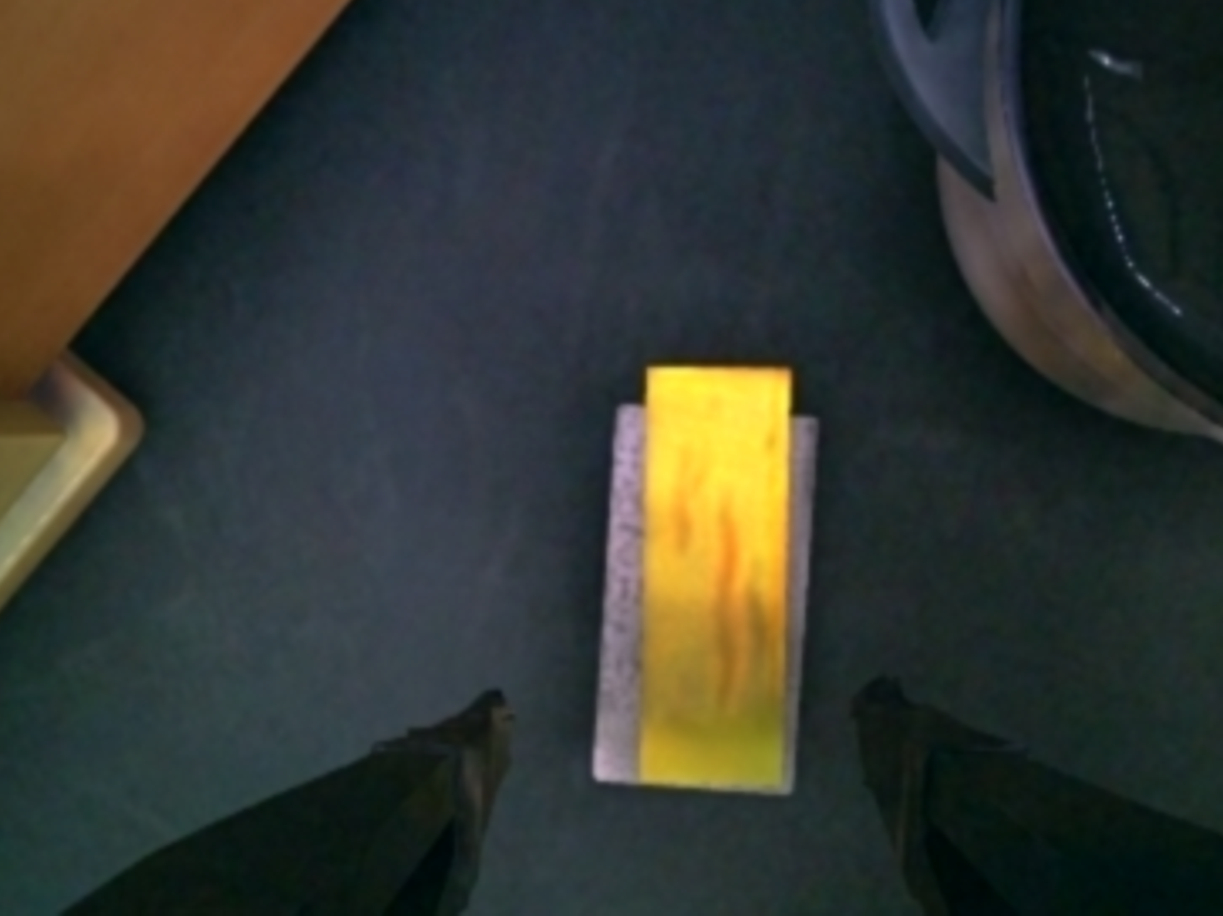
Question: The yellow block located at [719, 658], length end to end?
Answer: 7.3 cm.

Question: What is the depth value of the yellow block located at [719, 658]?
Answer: 15.1 cm.

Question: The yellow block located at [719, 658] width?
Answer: 2.4 cm.

